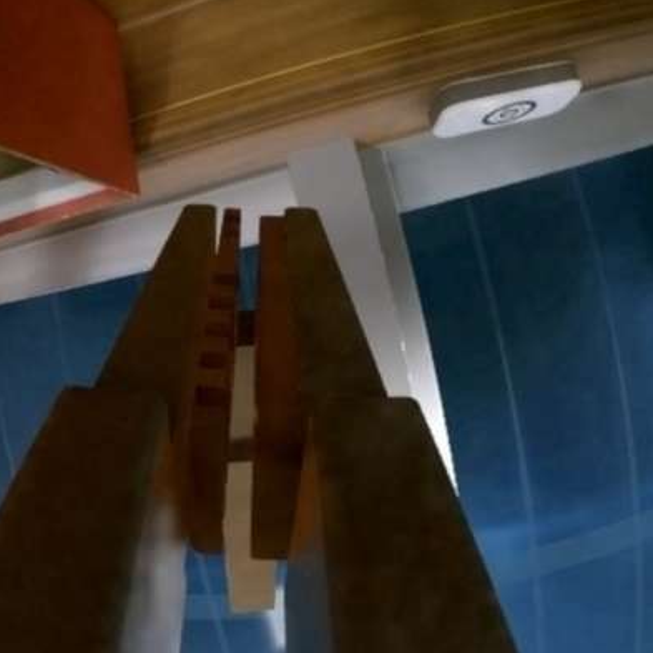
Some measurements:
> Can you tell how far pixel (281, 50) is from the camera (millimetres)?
276 millimetres
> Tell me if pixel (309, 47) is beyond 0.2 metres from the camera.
yes
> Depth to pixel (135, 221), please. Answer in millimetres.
368 millimetres
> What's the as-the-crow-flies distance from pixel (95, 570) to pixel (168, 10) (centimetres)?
34.1 centimetres
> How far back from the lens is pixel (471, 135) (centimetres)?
37.4 centimetres
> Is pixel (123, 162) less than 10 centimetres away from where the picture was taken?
no
